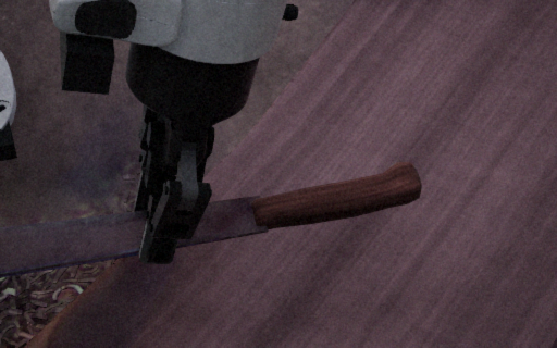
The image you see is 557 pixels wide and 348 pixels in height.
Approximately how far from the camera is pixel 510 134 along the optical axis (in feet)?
2.76

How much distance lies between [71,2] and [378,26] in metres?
0.42

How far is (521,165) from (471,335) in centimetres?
16.3

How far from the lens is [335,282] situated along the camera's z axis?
2.482 feet

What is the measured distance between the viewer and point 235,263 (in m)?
0.78

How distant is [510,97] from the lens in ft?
2.84

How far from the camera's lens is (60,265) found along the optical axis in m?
0.71

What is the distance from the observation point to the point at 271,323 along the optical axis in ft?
2.41

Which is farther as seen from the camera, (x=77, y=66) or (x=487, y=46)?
(x=487, y=46)

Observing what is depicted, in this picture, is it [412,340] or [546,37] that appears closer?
[412,340]

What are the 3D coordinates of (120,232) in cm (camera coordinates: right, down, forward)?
(-10.6, 3.9, 72.6)

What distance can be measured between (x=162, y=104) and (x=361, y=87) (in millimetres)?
308

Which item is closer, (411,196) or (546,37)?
(411,196)

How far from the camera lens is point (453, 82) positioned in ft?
2.90

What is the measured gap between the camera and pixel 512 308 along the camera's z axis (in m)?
0.73

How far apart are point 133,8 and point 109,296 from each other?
10.14 inches

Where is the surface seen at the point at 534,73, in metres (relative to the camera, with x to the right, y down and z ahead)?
(0.207, -0.081, 0.881)
